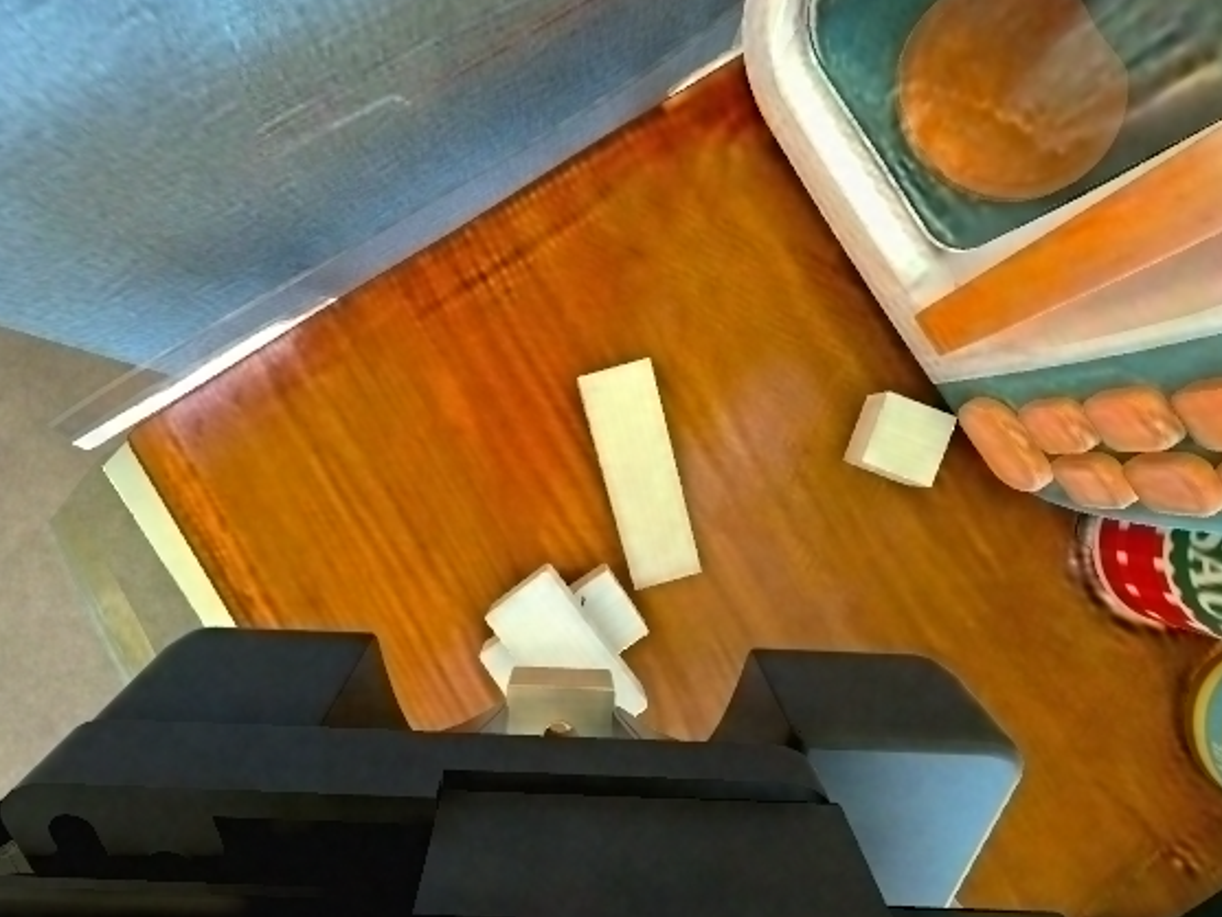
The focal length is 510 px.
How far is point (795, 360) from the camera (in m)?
0.214
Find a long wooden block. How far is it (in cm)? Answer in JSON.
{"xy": [628, 472], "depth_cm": 20.3}
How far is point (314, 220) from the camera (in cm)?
36.7
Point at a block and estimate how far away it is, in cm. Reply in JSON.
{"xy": [606, 589], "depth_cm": 19.8}
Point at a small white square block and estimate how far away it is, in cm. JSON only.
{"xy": [902, 444], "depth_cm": 19.8}
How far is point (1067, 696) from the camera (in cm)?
21.1
